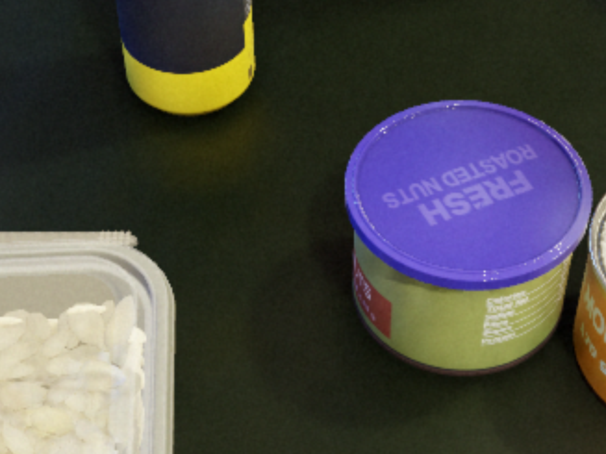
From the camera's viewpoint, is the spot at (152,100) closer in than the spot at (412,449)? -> No.
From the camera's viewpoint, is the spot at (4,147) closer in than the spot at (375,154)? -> No.
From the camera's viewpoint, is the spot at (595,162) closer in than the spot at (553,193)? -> No.
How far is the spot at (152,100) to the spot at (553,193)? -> The distance is about 7.7 in.
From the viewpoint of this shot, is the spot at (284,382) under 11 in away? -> No.
